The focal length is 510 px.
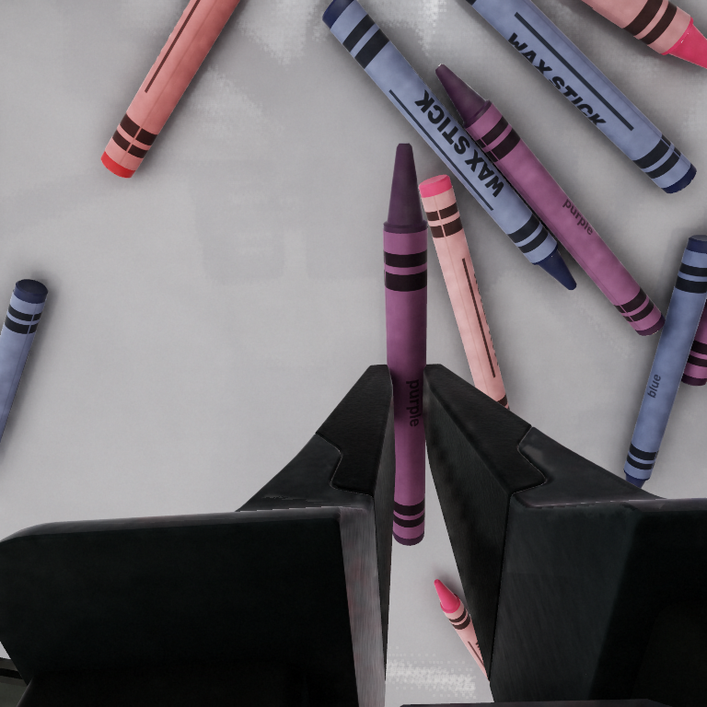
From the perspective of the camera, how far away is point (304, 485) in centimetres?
6.3

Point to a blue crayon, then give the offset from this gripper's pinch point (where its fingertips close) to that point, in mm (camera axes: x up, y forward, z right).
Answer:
[626, 128], offset (61, 7, 52)

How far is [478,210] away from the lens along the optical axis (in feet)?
0.450

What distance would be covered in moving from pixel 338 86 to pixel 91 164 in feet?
0.219

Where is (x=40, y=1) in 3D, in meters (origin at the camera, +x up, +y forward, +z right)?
(0.080, 0.117, -0.071)

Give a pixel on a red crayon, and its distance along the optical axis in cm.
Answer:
(138, 131), 12.2 cm

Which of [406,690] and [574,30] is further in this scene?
[406,690]

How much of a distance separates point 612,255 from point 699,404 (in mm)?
66

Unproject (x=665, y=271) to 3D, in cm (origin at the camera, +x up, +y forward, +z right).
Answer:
(2.3, 14.4, 8.8)

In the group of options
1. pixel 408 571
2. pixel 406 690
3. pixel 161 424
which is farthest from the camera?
pixel 406 690

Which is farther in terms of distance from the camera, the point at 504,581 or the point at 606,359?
the point at 606,359

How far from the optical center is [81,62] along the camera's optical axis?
0.402 ft

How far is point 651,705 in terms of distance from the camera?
26mm

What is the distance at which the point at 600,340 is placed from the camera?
0.154 m

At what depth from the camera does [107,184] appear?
0.136m

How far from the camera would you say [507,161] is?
0.408 feet

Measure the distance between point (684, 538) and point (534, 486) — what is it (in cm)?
2.5

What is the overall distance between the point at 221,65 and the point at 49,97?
0.144 feet

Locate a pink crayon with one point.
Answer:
(441, 192)

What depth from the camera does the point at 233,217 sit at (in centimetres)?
13.9
